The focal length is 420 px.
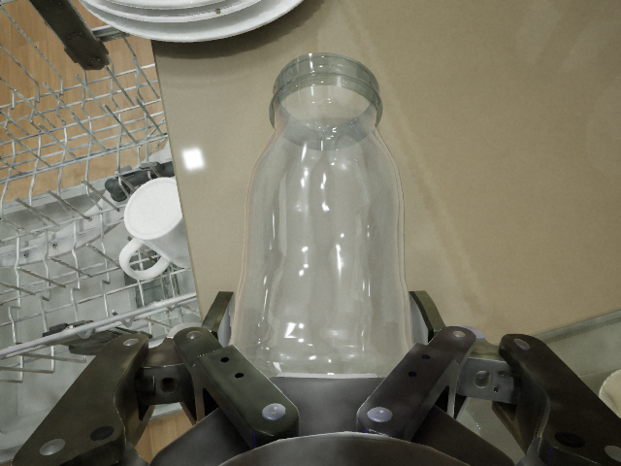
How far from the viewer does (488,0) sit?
302 millimetres

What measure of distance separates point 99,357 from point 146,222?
0.38 metres

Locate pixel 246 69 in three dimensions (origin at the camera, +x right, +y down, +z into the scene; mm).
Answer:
(-43, -110, 286)

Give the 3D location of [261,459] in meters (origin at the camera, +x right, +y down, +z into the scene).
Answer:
(-0.007, 0.034, 0.063)

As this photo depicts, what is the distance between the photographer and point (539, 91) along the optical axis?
0.892 feet

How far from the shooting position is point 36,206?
103.6cm

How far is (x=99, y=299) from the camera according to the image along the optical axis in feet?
3.20

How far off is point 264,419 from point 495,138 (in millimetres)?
228

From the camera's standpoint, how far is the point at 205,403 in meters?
0.12

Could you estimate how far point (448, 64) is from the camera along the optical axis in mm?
282

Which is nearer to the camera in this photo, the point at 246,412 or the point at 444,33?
the point at 246,412

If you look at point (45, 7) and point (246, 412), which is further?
point (45, 7)

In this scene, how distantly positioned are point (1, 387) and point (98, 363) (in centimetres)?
98.6

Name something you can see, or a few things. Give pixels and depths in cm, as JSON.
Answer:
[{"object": "white mug", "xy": [163, 214], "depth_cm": 48.6}]

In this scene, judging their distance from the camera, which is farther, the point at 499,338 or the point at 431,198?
the point at 431,198

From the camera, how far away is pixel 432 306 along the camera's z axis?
0.17 m

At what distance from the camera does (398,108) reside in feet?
0.89

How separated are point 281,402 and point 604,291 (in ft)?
0.66
